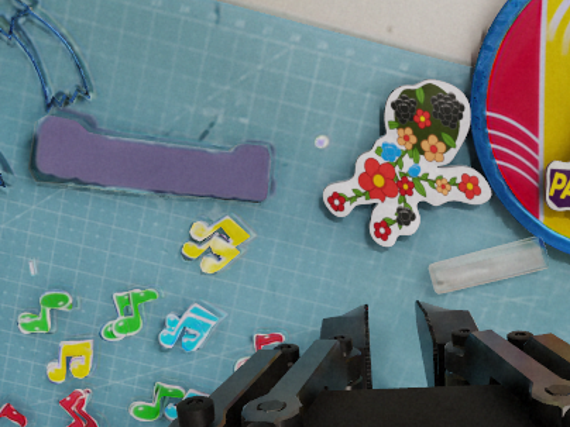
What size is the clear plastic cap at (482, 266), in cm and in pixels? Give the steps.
True size ≈ 4.3 cm
Edge pixels: (431, 279), (547, 251)
Apparent size = √((547 − 431)² + (279 − 251)²) = 119 px
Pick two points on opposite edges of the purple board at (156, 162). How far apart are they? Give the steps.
True size ≈ 8.5 cm
Edge pixels: (31, 147), (269, 176)
Apparent size = √((269 − 31)² + (176 − 147)²) = 240 px
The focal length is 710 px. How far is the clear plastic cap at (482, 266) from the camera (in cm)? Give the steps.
Distance from the camera = focal length × true size ÷ apparent size = 710 × 4.3 ÷ 119 = 25.7 cm
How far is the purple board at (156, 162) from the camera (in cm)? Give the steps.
Distance from the camera = focal length × true size ÷ apparent size = 710 × 8.5 ÷ 240 = 25.1 cm
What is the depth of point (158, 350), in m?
0.274
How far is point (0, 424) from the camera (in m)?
0.279
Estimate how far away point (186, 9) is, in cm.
25.1
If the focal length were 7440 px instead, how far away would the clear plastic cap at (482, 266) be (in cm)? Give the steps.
Distance from the camera = focal length × true size ÷ apparent size = 7440 × 4.3 ÷ 119 = 268.8 cm
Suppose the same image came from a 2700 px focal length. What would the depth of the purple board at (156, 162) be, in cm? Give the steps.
Distance from the camera = focal length × true size ÷ apparent size = 2700 × 8.5 ÷ 240 = 95.6 cm
